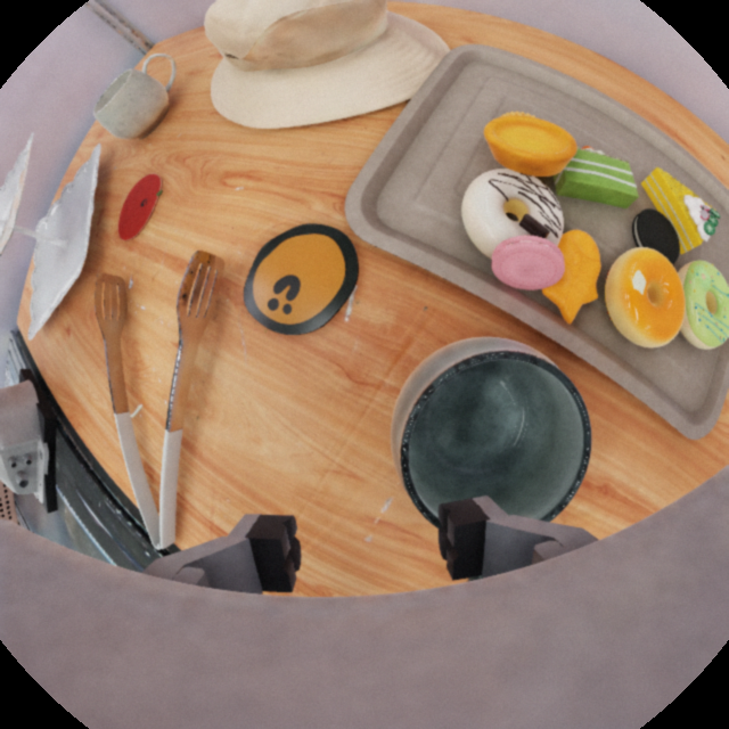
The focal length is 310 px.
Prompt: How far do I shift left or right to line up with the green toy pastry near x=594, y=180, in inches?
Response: right: 6.3 in

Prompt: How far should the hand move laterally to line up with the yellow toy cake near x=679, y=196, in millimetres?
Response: right: 241 mm

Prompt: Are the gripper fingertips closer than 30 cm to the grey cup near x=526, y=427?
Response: yep

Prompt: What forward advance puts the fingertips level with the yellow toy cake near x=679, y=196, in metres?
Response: about 0.038 m

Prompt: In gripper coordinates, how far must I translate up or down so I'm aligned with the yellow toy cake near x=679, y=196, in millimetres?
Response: up: 178 mm

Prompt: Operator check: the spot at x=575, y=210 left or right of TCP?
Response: right

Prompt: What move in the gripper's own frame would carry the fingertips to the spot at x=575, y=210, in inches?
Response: right: 6.1 in / up: 6.4 in / forward: 3.4 in

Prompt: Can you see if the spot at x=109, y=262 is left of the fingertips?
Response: yep

